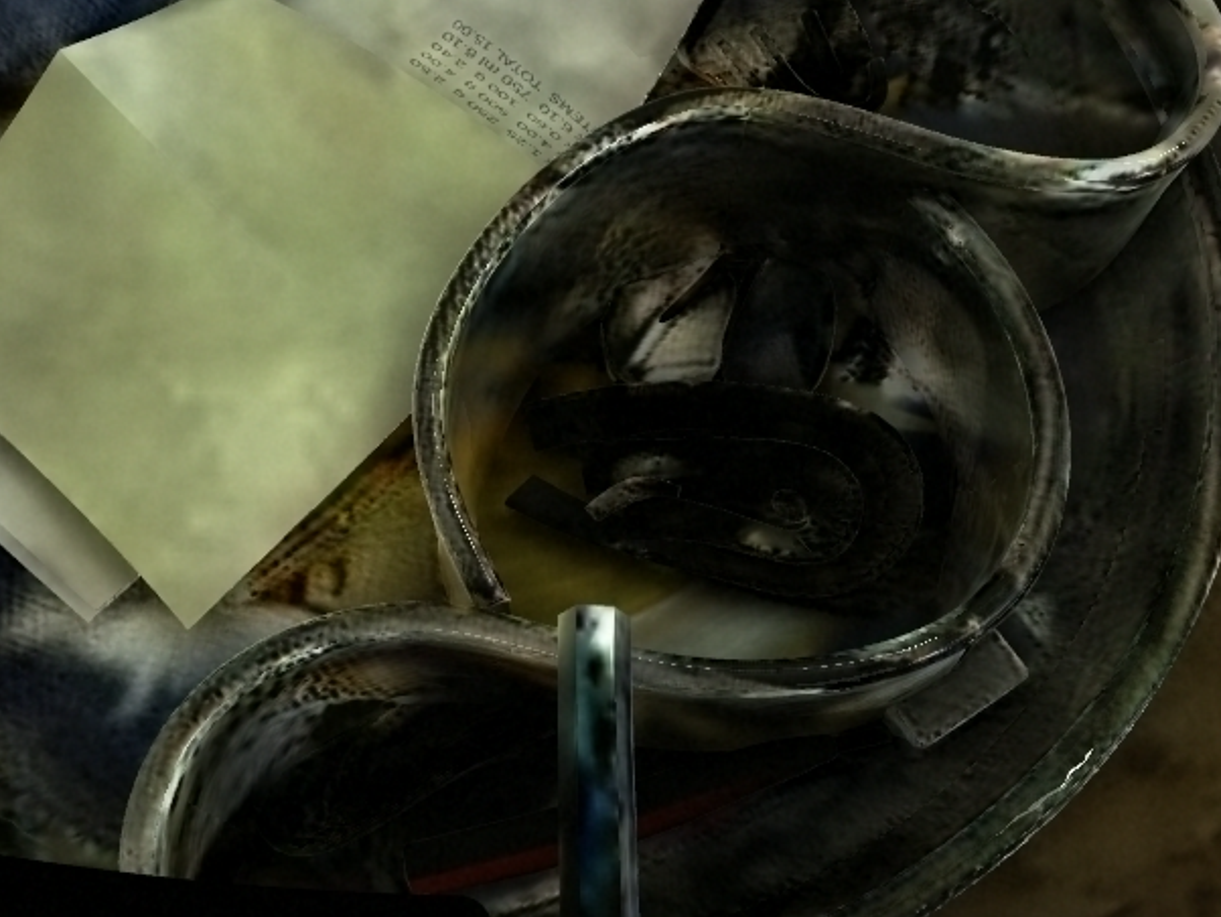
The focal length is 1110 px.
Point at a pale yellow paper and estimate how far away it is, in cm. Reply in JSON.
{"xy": [327, 199], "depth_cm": 21.7}
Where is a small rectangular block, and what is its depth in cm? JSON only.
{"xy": [927, 719], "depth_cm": 17.3}
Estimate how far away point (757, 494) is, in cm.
20.1
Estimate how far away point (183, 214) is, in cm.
20.7
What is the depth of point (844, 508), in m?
0.19
